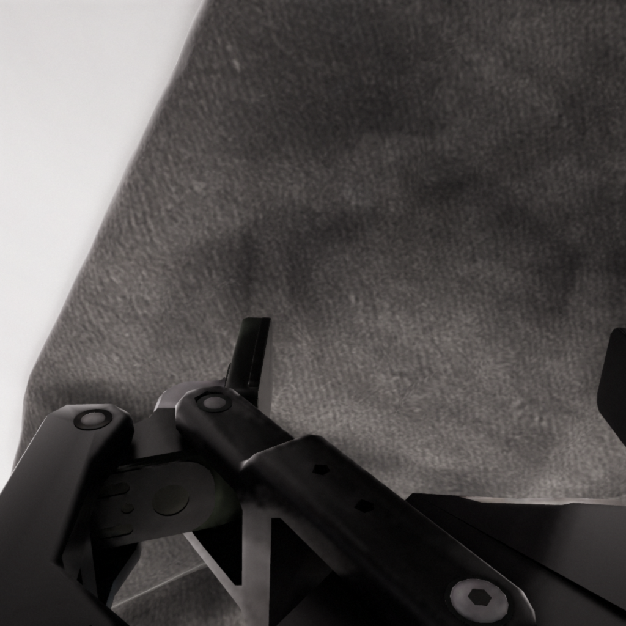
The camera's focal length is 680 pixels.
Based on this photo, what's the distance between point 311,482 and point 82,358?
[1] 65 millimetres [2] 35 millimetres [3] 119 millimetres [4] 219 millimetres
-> [3]
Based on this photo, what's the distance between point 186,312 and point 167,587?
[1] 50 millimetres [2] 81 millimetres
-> [2]
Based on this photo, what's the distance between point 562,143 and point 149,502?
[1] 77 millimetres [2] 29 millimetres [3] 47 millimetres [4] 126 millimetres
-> [4]
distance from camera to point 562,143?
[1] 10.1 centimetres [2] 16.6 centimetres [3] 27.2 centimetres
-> [2]
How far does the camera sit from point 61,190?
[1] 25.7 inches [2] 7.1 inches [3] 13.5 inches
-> [2]
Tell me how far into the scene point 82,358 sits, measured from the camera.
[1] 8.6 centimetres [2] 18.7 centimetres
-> [2]
